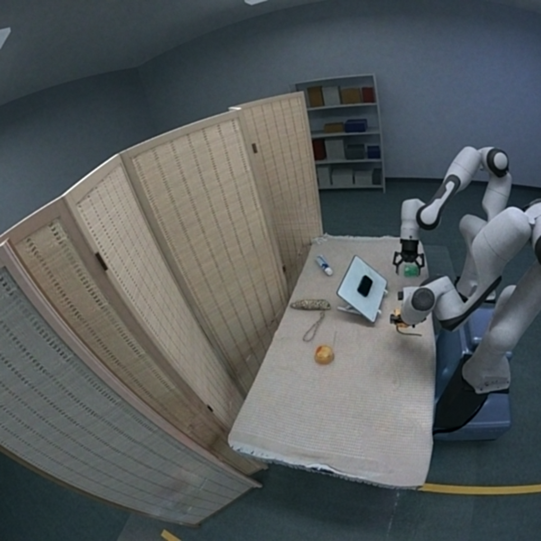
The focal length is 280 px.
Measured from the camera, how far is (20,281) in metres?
0.316

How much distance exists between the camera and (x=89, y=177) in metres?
0.523

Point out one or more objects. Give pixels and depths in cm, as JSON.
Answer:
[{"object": "orange jelly cup", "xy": [323, 359], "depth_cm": 106.4}, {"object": "whiteboard", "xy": [347, 295], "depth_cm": 117.0}]

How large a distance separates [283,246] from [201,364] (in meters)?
1.155

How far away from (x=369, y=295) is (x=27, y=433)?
136.0 centimetres

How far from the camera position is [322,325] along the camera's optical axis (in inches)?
49.31

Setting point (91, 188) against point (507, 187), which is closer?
point (91, 188)

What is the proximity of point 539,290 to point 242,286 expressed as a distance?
1174 millimetres

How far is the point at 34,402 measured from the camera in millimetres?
404

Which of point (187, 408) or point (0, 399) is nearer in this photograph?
point (0, 399)

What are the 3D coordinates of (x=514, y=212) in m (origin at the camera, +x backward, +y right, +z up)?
(-0.463, 0.566, 0.136)

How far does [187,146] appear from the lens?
2.972 feet

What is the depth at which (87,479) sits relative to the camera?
1.869 ft

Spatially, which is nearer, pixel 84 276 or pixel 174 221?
pixel 84 276

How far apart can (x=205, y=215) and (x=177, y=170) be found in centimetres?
21.3

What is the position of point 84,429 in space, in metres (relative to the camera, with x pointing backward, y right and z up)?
(-0.495, -0.452, -0.386)

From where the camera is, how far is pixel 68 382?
43.5cm

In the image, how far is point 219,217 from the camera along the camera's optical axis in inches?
43.30
